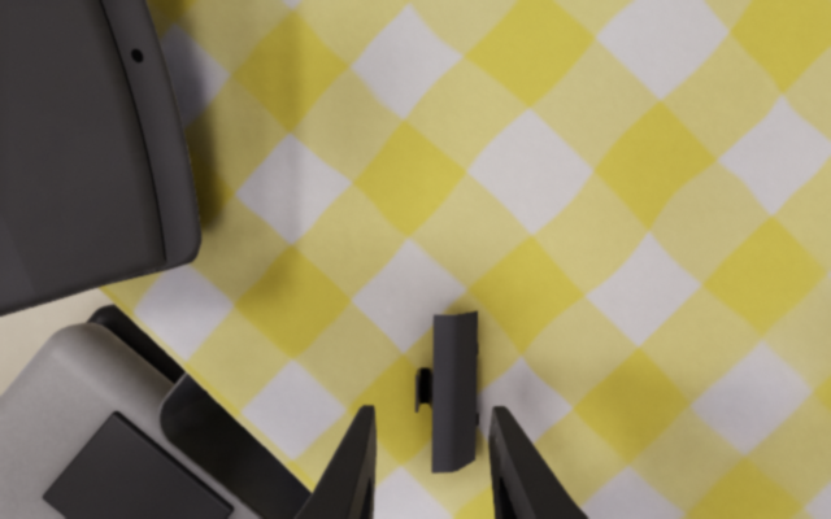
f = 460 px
How far is the fingertip position from point (35, 144)?
About 11.8 centimetres.
depth of the black battery cover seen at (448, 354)
About 15.7 centimetres.
Determine whether point (126, 79) is within 26 centimetres of the end-effector fingertips.
Yep.
